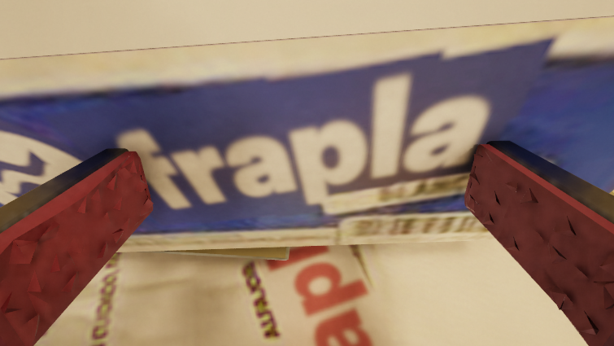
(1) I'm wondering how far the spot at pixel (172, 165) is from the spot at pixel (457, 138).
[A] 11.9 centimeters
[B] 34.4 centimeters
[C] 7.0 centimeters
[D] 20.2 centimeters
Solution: C
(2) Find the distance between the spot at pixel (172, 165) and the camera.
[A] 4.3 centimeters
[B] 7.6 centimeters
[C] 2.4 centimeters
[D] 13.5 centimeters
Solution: B
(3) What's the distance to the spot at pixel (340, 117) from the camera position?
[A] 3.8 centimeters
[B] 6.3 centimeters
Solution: B
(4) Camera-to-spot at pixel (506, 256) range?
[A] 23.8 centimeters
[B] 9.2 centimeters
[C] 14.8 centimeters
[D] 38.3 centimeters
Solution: C
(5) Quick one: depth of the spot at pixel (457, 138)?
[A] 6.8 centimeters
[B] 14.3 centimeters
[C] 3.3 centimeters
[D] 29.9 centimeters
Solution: A
